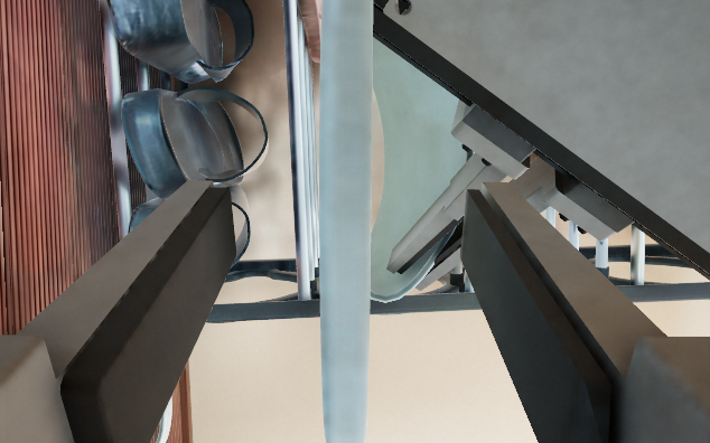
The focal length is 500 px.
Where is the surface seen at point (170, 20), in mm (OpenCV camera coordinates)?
(-140, -153, 381)

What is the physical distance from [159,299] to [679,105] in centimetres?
13.7

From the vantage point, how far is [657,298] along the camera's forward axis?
41.9 centimetres

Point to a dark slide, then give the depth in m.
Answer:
(171, 131), 0.413 m

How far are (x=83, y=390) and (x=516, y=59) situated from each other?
129mm

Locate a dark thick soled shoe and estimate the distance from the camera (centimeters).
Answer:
(184, 54), 43.8 centimeters

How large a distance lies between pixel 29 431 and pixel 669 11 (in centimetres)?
14.3

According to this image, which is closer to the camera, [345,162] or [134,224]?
[345,162]

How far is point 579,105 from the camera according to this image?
13.8cm

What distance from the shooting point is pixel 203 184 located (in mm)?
78

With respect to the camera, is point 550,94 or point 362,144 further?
point 550,94

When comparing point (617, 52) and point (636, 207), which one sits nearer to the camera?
point (617, 52)

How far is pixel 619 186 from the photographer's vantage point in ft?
0.490

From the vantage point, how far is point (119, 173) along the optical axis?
397 millimetres

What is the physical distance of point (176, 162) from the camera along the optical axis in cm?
38.8

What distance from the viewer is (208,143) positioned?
536 mm

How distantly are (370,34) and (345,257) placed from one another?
1.16 inches

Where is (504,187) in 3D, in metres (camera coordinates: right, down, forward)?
(0.023, -0.005, 0.078)

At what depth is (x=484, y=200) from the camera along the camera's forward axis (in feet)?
0.244
